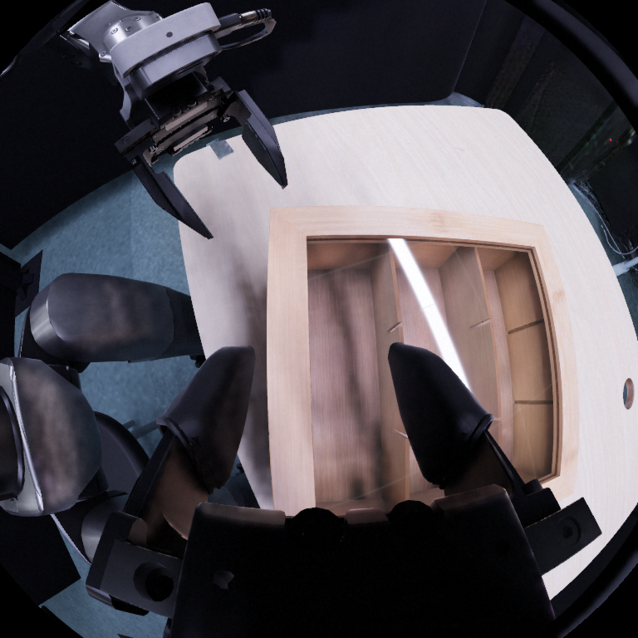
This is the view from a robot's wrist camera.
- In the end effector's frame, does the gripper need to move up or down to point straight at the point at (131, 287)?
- down
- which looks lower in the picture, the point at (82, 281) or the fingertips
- the fingertips
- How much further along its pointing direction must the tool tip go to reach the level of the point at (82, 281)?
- 0.123 m
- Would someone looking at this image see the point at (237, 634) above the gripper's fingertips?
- no
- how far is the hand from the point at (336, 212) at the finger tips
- 0.106 m
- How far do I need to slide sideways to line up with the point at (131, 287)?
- left by 0.207 m
